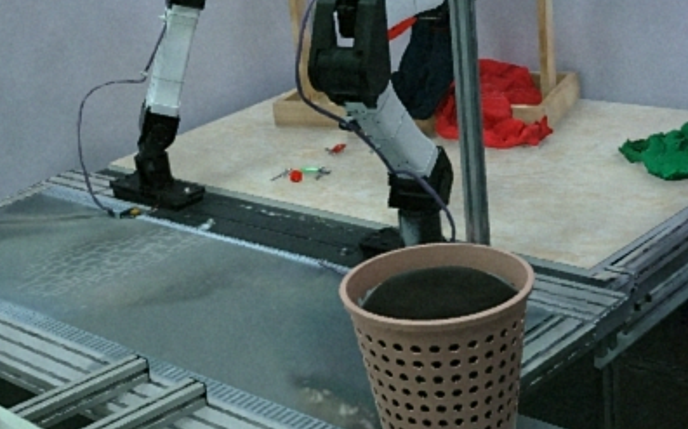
**Need to know if pixel 266,129 is further from the camera than pixel 407,2. Answer yes or no.**
yes

**Depth ordering question: the wooden clothes rack near 549,79 in front of the green cloth near 668,158 relative to the camera? Answer yes or no.**
no

**What's the distance to pixel 16,158 from the camera position? [feet] Use a full sentence.**
Pixel 16,158 has a depth from the camera of 7.6 feet.

**Between pixel 379,205 and pixel 388,353, what's closest to the camera? Use a full sentence.**
Of pixel 379,205 and pixel 388,353, the lower depth value goes to pixel 388,353.

**Pixel 556,228 vs pixel 247,49: is the first one farther from the camera? Answer yes or no.**
no

**Find the real distance, not the image one, between the green cloth near 668,158 and the wooden clothes rack near 549,79. [feet] Use a full sentence.**
The 3D distance between the green cloth near 668,158 and the wooden clothes rack near 549,79 comes to 1.3 feet.

**how far apart pixel 247,49 and pixel 379,205
[feet] Use a full sentence.**
Taking depth into account, pixel 247,49 and pixel 379,205 are 2.8 feet apart.

